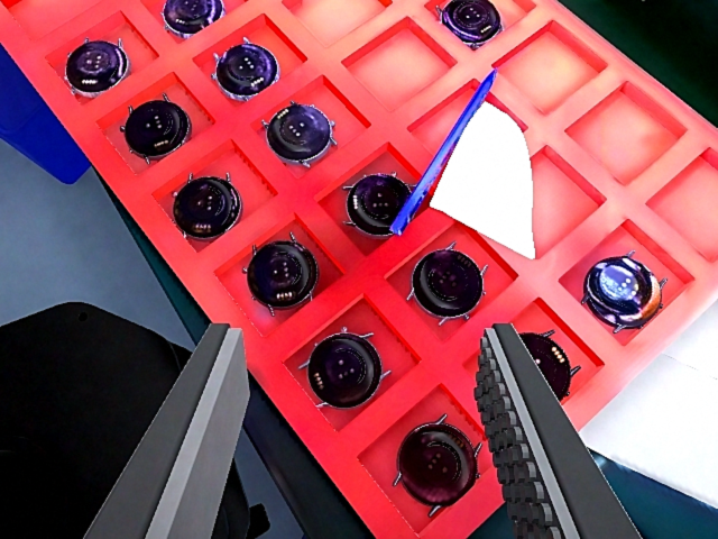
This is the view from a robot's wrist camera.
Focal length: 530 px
what's the real distance the point at (138, 163) to the white tissue at pixel (495, 177)
Tell me briefly.
Answer:
Around 0.23 metres, point to point.
Given the white tissue at pixel (495, 177) and the point at (505, 407), return the one farther from the camera. Answer in a sentence.
Answer:
My answer is the white tissue at pixel (495, 177).
I want to know how far the point at (603, 466) is from the point at (505, 407). Tell me briefly.
Answer:
Just about 0.25 metres.
Depth of the point at (603, 466) from the viewer? Answer in a sentence.
Answer:
It's about 0.31 metres away.
the depth at the point at (191, 327)? Tell me briefly.
Answer:
0.33 metres or so.
farther from camera: the point at (608, 115) or the point at (314, 514)? Tell me briefly.
Answer:
The point at (608, 115), by depth.
